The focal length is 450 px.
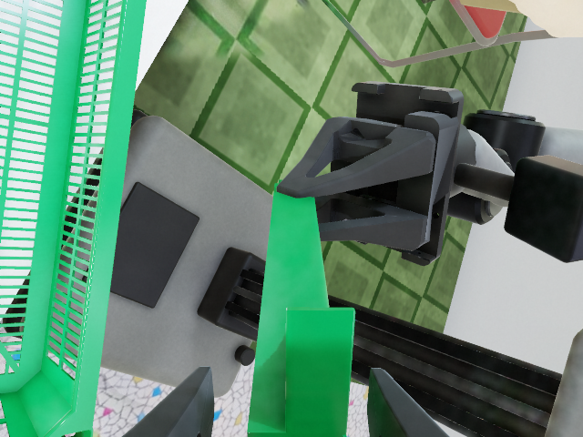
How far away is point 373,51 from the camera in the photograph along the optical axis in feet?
4.824

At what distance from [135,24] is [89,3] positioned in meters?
0.053

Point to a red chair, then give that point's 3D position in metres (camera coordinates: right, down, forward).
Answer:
(475, 22), at (0.434, -0.462, 1.067)

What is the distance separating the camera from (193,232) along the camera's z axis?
36.09 inches

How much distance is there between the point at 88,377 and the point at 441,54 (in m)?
1.345

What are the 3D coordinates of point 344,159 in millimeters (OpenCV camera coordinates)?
(30, -33, 253)

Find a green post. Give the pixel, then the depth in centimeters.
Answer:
[296, 319], 7.5 centimeters

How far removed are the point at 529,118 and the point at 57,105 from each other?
1.127ft

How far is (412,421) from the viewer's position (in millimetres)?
80

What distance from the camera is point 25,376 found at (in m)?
0.282

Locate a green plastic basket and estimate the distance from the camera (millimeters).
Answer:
(34, 404), 267 millimeters

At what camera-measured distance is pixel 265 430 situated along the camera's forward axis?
0.280 ft

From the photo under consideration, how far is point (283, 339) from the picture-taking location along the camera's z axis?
0.362 feet

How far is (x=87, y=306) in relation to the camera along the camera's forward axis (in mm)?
251

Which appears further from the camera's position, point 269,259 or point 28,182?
point 28,182

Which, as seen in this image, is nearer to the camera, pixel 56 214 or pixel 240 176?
pixel 56 214

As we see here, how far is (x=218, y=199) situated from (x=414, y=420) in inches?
34.85

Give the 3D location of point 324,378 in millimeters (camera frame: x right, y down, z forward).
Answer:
(6, 28, 80)

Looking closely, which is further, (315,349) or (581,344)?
(581,344)

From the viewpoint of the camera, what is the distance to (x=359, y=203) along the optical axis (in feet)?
0.848
